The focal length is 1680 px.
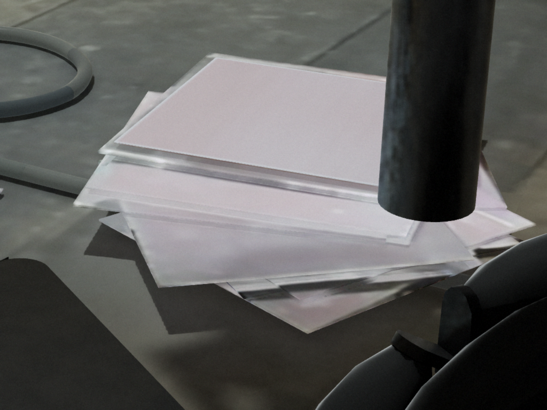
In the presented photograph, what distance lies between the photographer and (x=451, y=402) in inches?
10.58

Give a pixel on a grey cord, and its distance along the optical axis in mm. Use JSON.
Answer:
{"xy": [48, 42], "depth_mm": 855}

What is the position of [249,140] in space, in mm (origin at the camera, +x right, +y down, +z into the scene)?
(-10, -26, 685)

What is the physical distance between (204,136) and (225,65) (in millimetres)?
92

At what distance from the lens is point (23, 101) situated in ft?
2.521

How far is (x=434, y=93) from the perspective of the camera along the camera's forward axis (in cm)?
32.3

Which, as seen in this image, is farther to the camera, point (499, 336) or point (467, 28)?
point (467, 28)

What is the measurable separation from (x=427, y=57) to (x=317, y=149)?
0.358 meters

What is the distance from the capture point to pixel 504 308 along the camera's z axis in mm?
286

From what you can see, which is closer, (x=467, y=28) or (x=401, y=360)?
(x=401, y=360)

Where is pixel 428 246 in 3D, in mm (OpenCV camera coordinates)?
(57, 15, 621)

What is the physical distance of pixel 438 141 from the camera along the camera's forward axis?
1.074 ft

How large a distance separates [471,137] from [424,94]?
0.046ft

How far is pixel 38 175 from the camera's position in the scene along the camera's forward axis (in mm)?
694

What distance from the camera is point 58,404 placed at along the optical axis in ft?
0.863

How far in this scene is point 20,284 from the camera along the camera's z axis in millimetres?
301

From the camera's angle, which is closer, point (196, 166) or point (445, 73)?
point (445, 73)

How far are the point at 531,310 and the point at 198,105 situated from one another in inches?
17.85
